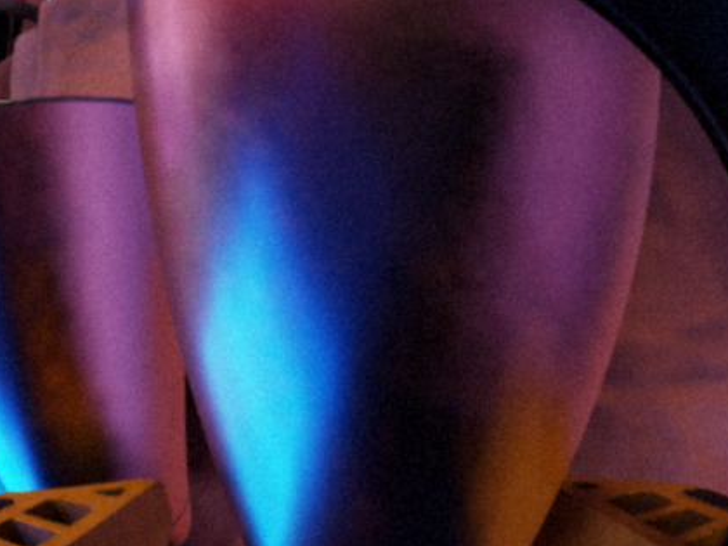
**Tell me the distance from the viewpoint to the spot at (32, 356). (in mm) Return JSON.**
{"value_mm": 72}

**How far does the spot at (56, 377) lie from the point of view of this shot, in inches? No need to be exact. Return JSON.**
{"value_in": 3}

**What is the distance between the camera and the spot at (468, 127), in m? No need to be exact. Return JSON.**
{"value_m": 0.03}

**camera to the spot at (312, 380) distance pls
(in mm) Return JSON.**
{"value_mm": 42}

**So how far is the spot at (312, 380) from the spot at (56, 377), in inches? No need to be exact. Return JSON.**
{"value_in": 3}

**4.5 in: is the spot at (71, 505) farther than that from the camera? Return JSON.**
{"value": false}

